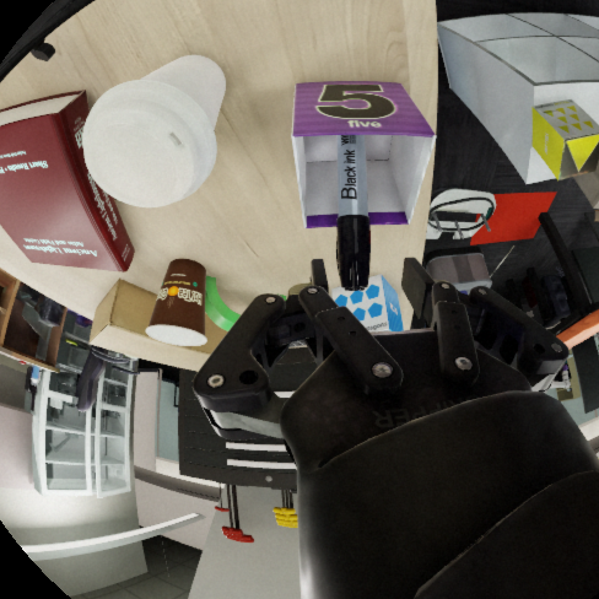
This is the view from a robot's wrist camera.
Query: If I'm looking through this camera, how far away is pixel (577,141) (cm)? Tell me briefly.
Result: The photo places pixel (577,141) at a depth of 25.1 cm.
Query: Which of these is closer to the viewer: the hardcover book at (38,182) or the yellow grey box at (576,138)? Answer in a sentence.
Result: Between the hardcover book at (38,182) and the yellow grey box at (576,138), the one more in the foreground is the hardcover book.
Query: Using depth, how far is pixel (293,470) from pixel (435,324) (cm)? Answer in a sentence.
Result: A straight line from pixel (293,470) to pixel (435,324) would be 74.2 cm long.
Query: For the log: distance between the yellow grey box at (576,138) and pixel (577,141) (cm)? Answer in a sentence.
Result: The distance of the yellow grey box at (576,138) from pixel (577,141) is about 1.1 cm.
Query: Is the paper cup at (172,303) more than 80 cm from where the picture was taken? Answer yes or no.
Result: No
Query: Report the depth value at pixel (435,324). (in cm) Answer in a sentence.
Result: From where the picture was taken, pixel (435,324) is about 10.1 cm away.
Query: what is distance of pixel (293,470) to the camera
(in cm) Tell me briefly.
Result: Looking through the camera, pixel (293,470) is about 67.3 cm away.
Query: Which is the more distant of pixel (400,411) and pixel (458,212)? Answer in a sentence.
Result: Between pixel (458,212) and pixel (400,411), the one that lies farther from the camera is pixel (458,212).
